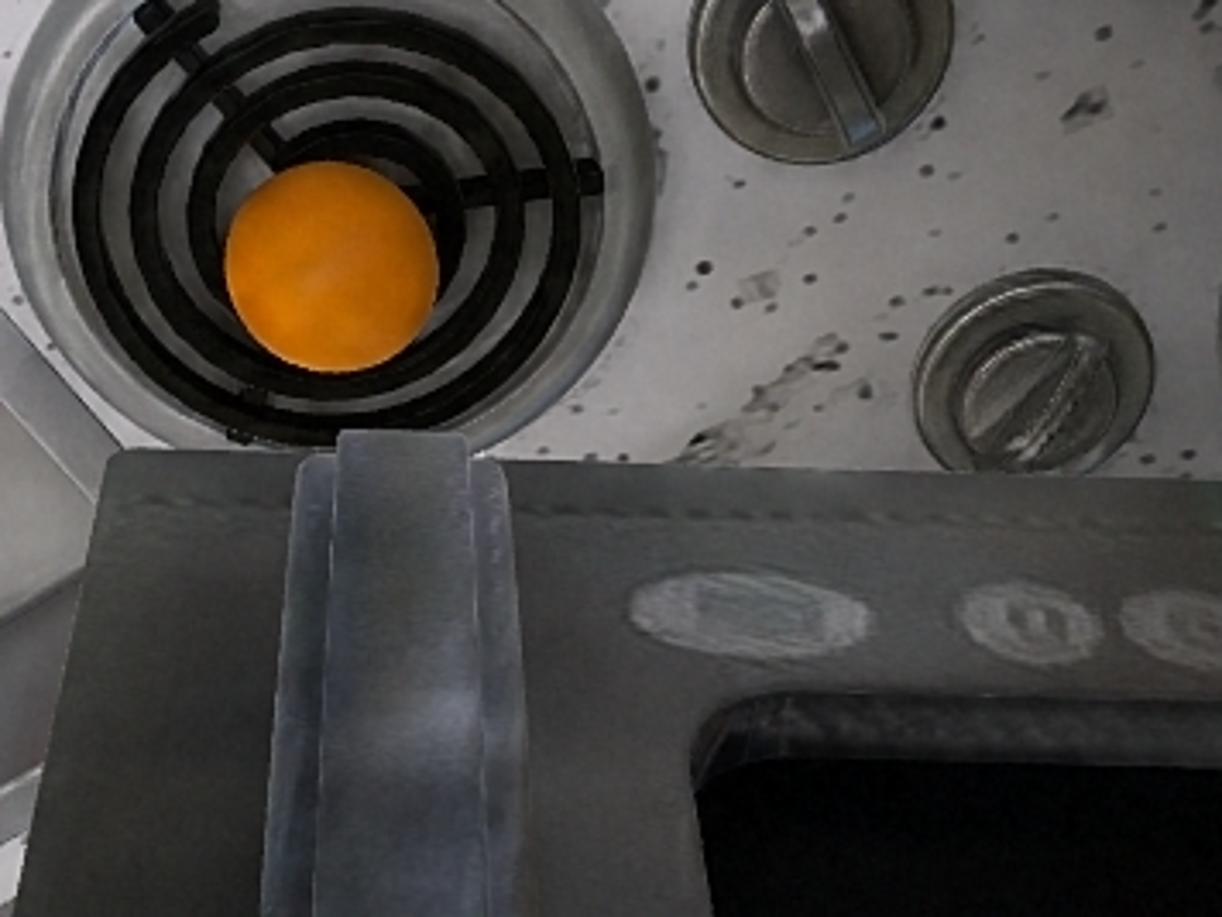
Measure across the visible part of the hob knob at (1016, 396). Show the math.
Actual size: about 3.5 cm
Edge pixels: (955, 396), (1119, 396)
Apparent size = 1119 - 955 = 164 px
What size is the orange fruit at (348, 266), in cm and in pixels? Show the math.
Actual size: about 4.1 cm
Edge pixels: (227, 266), (439, 266)
Apparent size = 439 - 227 = 212 px
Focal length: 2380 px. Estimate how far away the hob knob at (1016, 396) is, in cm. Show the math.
Distance = focal length * actual size / apparent size = 2380 * 3.5 / 164 = 50.8 cm
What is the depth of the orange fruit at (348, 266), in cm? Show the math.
Distance = focal length * actual size / apparent size = 2380 * 4.1 / 212 = 46.0 cm
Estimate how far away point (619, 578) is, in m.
0.246
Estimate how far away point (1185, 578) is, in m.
0.251
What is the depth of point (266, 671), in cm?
23.0
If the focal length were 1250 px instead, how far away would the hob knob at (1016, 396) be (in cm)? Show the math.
Distance = focal length * actual size / apparent size = 1250 * 3.5 / 164 = 26.7 cm
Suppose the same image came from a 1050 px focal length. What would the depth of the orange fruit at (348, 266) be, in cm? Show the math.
Distance = focal length * actual size / apparent size = 1050 * 4.1 / 212 = 20.3 cm
